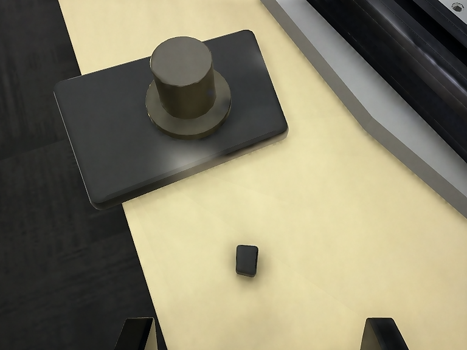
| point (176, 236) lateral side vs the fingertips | Left. |
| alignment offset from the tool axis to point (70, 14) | Left: 3.7 inches, up: 3.4 inches. |
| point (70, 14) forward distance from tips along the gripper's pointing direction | 5.2 inches. |
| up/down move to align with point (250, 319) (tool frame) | Down: 0.8 inches. |
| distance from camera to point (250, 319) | 5.6 inches. |
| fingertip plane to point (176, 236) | 1.8 inches. |
